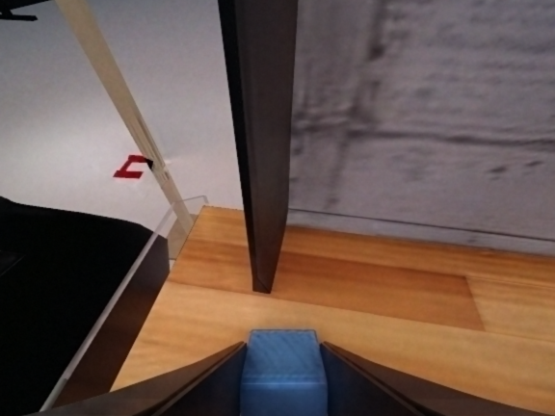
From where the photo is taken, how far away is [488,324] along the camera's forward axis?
0.104 meters

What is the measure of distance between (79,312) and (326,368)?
0.925 feet

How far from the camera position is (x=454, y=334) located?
0.101 meters

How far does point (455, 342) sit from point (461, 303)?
0.021 meters

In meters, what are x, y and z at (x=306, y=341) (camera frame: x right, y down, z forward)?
(0.012, 0.056, 0.090)

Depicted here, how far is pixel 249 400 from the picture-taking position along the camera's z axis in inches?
2.81

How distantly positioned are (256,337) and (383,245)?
0.088 meters

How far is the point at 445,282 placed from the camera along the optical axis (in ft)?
0.386

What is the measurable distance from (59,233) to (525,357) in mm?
354

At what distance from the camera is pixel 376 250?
131mm

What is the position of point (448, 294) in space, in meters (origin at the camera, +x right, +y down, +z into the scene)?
(0.089, 0.046, 0.113)

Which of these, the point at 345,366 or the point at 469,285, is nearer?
the point at 345,366

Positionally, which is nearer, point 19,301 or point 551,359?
point 551,359

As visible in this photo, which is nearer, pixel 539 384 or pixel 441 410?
pixel 441 410

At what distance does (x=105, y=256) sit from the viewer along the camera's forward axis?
0.278 metres

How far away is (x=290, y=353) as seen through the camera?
84mm

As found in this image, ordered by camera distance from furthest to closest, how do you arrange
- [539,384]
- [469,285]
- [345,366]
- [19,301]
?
1. [19,301]
2. [469,285]
3. [539,384]
4. [345,366]

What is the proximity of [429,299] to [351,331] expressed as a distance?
1.79 inches

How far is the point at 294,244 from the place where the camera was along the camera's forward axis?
13.4 cm

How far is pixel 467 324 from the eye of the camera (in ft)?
0.341

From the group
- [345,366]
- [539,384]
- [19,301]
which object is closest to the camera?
[345,366]

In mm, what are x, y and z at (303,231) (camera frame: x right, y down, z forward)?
(16, 16, 140)

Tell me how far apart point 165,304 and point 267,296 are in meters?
0.051
